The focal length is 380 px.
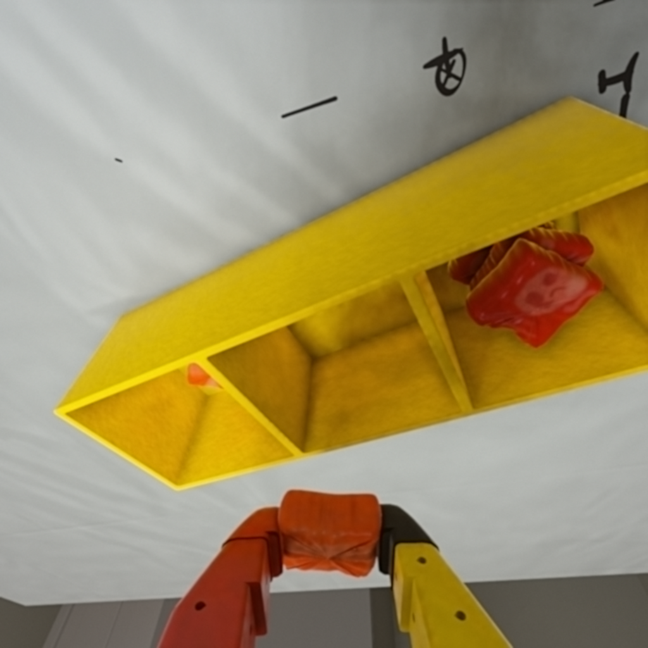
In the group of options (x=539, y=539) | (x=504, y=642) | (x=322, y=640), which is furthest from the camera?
(x=322, y=640)

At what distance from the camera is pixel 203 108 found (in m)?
0.088

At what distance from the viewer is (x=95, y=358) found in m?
0.113

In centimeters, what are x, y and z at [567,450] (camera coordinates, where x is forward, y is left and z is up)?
(17.5, -11.3, -5.9)

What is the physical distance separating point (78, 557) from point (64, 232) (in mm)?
303

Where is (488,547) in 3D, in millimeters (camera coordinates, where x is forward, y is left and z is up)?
(253, -110, -150)

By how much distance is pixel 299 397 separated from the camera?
11.9 centimetres

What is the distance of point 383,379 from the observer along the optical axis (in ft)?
0.377

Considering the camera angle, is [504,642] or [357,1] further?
[357,1]

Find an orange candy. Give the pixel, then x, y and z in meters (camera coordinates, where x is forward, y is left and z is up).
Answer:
(318, 535), at (0.073, 0.001, -0.041)

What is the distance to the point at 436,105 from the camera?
86mm

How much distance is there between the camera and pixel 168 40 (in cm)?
8.0

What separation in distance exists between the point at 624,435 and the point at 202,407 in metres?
0.181

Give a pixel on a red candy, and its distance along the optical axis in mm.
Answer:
[537, 297], 81 mm

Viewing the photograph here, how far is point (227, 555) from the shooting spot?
0.067 m

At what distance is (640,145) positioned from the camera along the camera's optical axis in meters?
0.060

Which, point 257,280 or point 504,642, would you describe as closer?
point 504,642

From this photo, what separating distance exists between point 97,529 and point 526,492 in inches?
10.72

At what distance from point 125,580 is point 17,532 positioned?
0.109m
